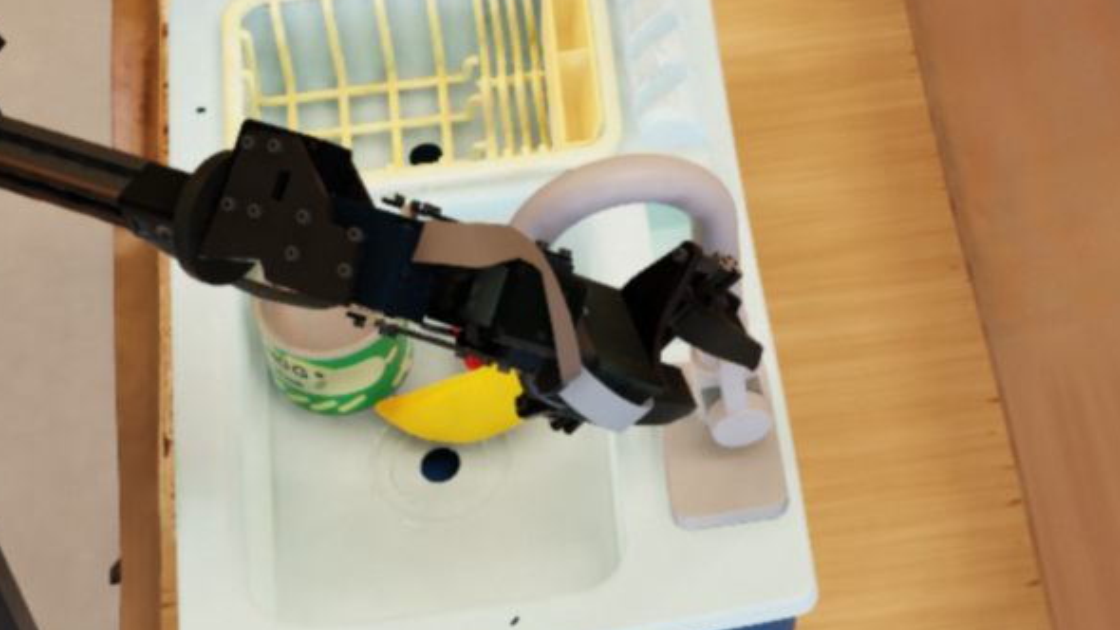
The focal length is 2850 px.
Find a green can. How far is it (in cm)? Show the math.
Position in the image: (371, 378)
Edge pixels: (273, 374), (408, 374)
Size in the image = 408 - 273 = 135 px
Real size ~ 6.0 cm
Depth = focal length * real size / size in the image = 2850 * 6.0 / 135 = 126.7 cm
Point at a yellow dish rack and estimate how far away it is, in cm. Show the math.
Position in the image: (560, 71)
Edge pixels: (224, 101), (613, 54)
Size in the image = sqrt((613 - 224)**2 + (101 - 54)**2) = 392 px
Real size ~ 18.2 cm
Depth = focal length * real size / size in the image = 2850 * 18.2 / 392 = 132.3 cm
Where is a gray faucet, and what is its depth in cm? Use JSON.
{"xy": [610, 177], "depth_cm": 106.3}
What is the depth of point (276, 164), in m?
1.000
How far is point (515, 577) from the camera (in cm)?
123.4
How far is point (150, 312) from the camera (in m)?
1.375
